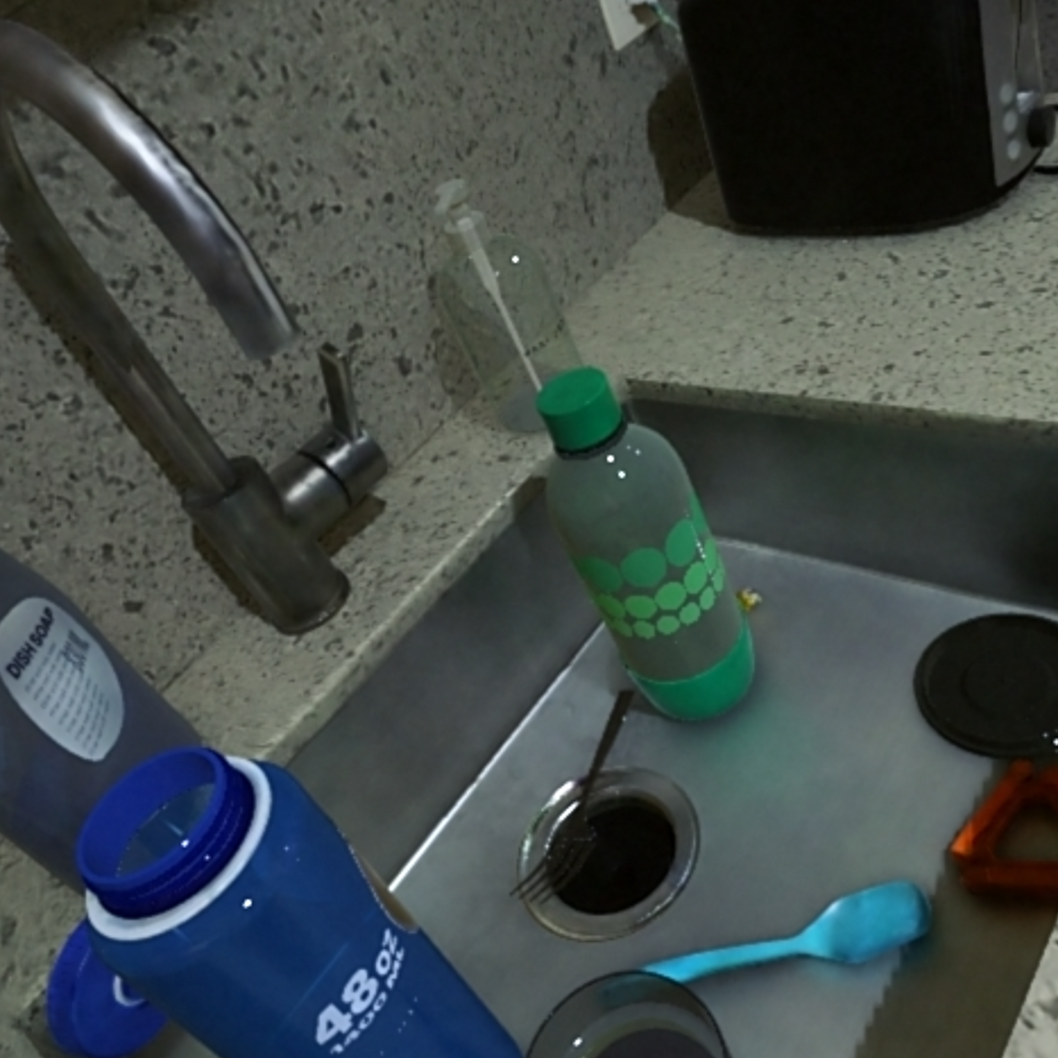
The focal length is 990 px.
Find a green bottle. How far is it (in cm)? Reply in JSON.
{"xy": [644, 544], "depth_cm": 55.6}
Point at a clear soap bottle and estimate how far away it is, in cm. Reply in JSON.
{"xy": [513, 288], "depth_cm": 64.4}
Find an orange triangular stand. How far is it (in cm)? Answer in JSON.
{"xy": [977, 846], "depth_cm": 52.0}
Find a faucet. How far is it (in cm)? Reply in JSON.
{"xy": [263, 522], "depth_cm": 58.6}
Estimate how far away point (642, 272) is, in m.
0.85
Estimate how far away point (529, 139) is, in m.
0.79
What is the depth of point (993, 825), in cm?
52.6
